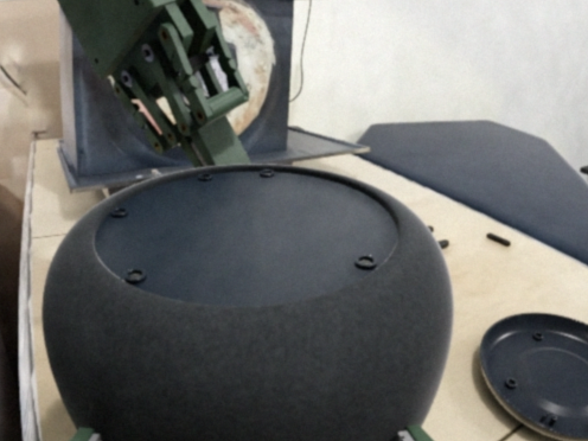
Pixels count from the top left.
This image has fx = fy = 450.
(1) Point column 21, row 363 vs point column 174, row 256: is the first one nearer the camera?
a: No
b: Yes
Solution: a
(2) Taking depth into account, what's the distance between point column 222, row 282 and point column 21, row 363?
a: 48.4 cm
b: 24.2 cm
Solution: b
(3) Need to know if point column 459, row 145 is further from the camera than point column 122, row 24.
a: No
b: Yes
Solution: b
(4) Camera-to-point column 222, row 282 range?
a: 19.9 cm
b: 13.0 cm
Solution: b
